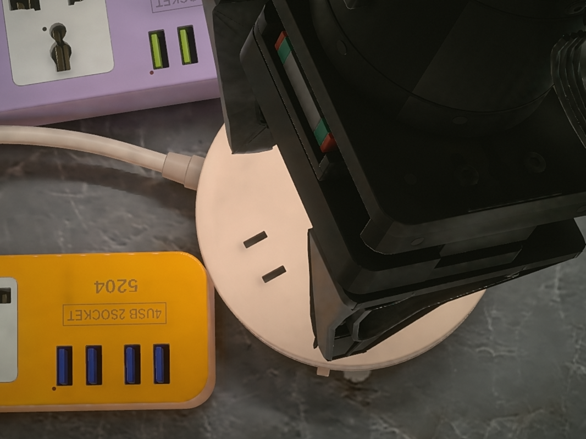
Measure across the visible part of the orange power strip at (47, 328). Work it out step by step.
Actual span ≈ 5.1 cm
Opposite edges: (46, 254), (49, 411)
Span in pixels = √((49 − 46)² + (411 − 254)²) = 157 px
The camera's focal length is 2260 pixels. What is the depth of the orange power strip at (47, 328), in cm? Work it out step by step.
Distance = focal length × actual span ÷ span in pixels = 2260 × 5.1 ÷ 157 = 73.4 cm
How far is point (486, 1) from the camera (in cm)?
46.8
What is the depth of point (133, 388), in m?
0.722
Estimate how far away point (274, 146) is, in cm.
73.1
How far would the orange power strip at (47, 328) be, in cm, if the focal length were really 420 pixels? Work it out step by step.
Distance = focal length × actual span ÷ span in pixels = 420 × 5.1 ÷ 157 = 13.6 cm
